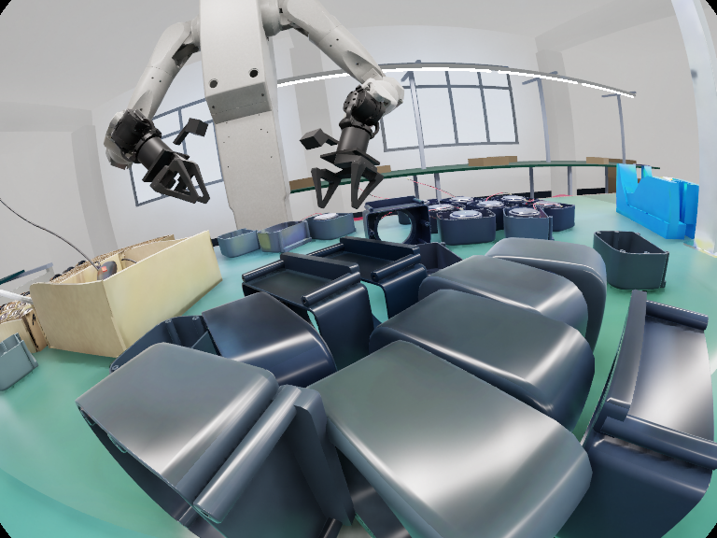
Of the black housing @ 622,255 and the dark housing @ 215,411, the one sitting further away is the black housing.
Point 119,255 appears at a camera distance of 39.3cm.
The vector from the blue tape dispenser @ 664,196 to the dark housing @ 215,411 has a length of 55.7cm.
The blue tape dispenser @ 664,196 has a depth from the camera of 28.0cm.
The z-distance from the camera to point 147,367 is 6.2cm.
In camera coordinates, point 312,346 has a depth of 10.2cm.
